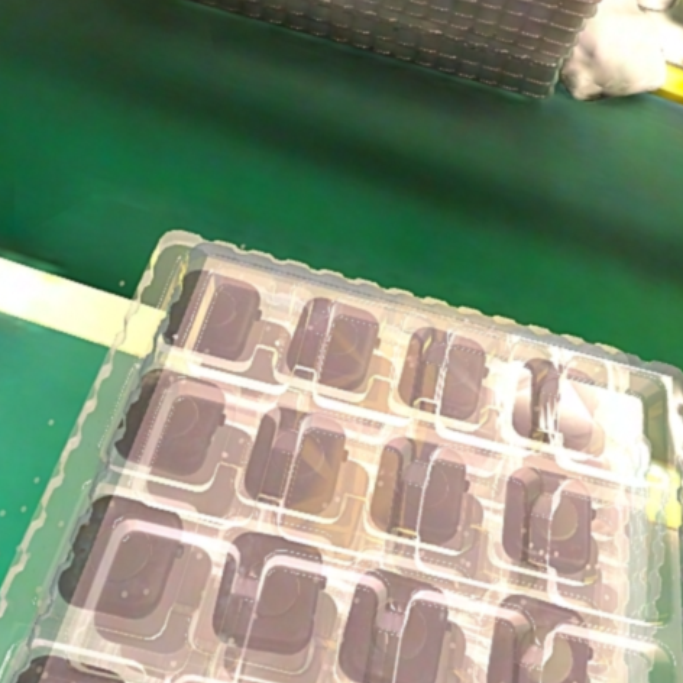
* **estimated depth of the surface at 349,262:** 17 in
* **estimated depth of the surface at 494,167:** 20 in
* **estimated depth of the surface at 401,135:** 21 in
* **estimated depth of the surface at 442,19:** 21 in
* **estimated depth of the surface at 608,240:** 19 in
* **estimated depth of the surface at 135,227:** 17 in
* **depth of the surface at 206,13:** 22 in
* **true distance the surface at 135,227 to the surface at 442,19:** 11 in
